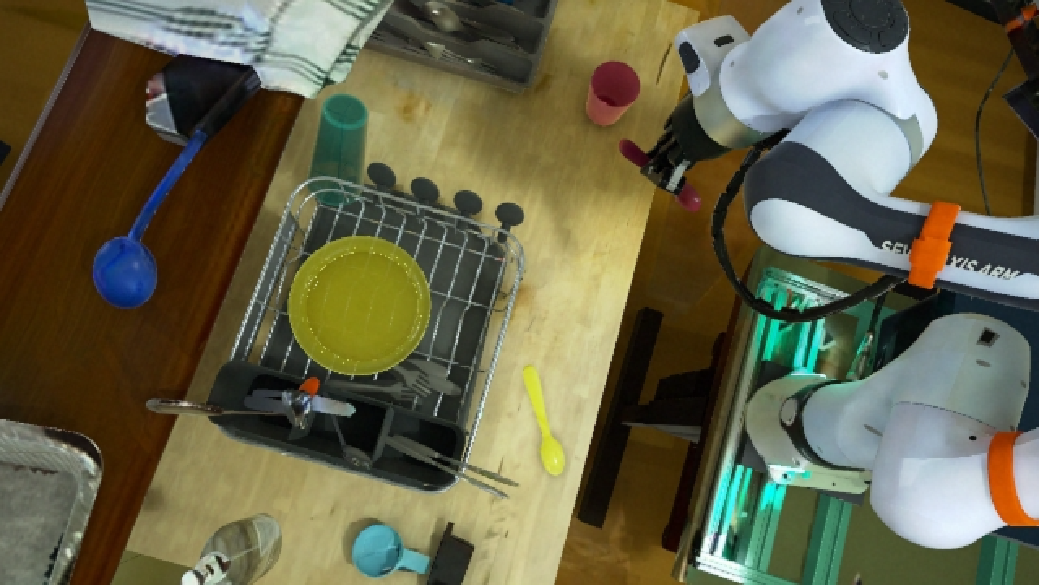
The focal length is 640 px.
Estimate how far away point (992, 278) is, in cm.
43.9
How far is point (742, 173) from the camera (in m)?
0.645
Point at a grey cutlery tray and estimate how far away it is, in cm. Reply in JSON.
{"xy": [525, 30], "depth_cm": 102.6}
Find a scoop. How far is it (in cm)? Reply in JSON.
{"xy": [375, 546], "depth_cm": 87.2}
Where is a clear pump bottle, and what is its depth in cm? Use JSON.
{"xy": [250, 558], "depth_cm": 70.1}
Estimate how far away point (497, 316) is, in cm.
95.3
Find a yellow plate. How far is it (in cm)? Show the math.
Location: (379, 281)
Edge pixels: (288, 305), (430, 305)
Size in pixels = 430 − 288 = 142 px
Actual size ≈ 18.4 cm
Distance from the camera = focal length × actual size ÷ size in pixels = 640 × 18.4 ÷ 142 = 82.9 cm
